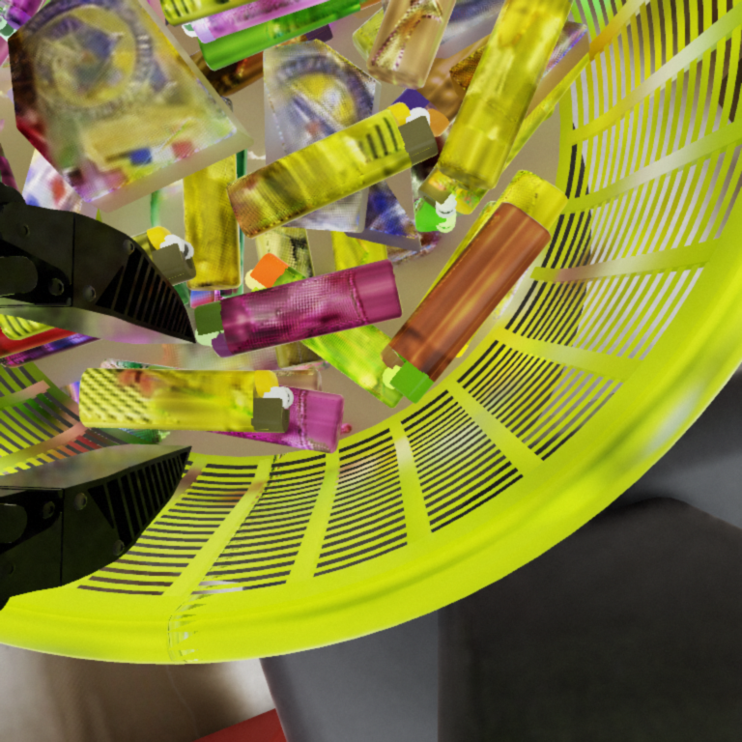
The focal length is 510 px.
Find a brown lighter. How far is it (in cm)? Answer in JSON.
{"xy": [443, 338], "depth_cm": 17.9}
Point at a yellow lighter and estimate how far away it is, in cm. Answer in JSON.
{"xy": [119, 398], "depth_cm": 18.2}
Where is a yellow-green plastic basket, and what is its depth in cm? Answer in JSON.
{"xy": [450, 553], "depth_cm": 11.7}
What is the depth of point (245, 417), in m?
0.177
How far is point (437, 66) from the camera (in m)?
0.192
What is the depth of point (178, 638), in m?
0.124
